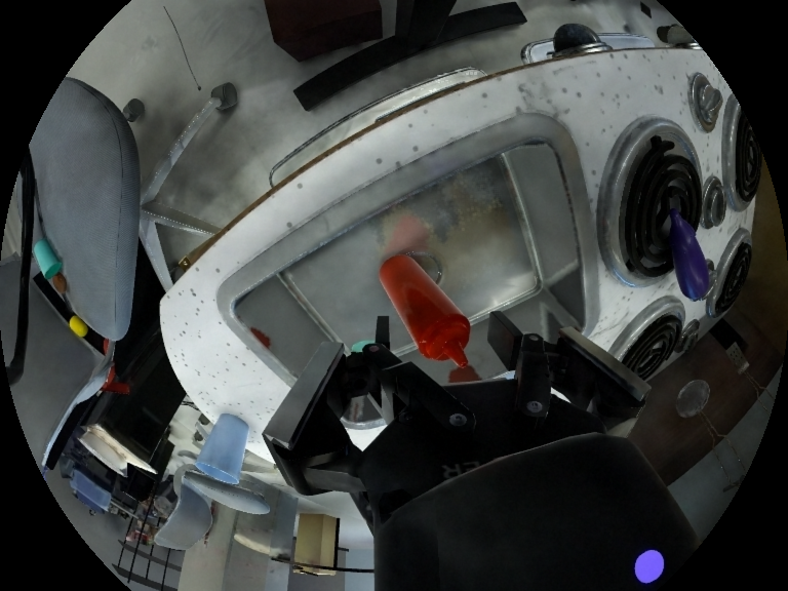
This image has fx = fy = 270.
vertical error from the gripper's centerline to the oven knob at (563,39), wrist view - 9 inches up
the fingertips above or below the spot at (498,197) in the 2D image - below
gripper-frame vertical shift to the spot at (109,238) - 3 inches up
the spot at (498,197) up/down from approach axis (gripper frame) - 3 inches up
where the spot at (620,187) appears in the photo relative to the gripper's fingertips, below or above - above
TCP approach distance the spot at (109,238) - 3 inches
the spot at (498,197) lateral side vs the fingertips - right
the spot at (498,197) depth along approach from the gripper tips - 2 inches
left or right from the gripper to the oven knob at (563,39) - right
